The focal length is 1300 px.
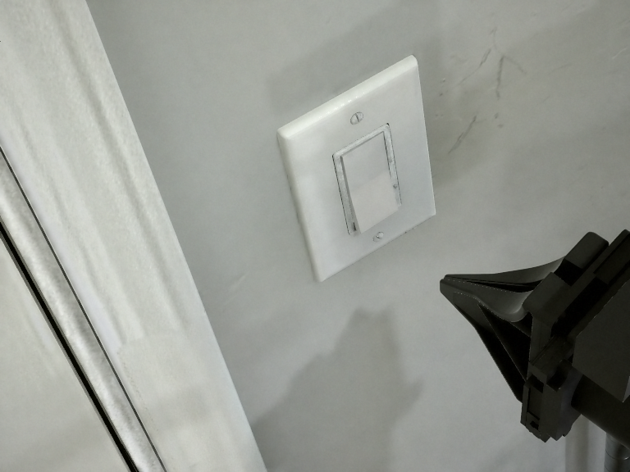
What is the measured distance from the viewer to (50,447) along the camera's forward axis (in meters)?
0.70

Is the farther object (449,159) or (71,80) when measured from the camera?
(449,159)

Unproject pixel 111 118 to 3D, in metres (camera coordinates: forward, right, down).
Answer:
(0.547, -0.086, -0.050)

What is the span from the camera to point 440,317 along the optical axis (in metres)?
0.82

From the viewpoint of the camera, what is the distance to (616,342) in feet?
1.64

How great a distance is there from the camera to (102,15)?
52.9 cm

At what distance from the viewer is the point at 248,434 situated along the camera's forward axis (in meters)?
0.76

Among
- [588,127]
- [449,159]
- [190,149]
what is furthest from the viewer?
[588,127]

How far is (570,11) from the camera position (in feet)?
2.28

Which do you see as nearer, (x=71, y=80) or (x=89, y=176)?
(x=71, y=80)

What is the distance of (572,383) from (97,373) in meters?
0.26

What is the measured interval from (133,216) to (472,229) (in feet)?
0.84

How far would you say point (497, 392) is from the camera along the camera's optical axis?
0.93 metres

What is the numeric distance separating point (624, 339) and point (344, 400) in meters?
0.34

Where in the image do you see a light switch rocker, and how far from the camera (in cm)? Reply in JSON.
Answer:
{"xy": [379, 191], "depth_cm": 68.6}

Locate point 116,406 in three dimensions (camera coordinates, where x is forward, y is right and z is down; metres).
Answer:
(0.713, -0.109, 0.094)

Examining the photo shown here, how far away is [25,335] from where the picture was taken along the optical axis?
2.091ft

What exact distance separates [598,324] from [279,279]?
0.24 m
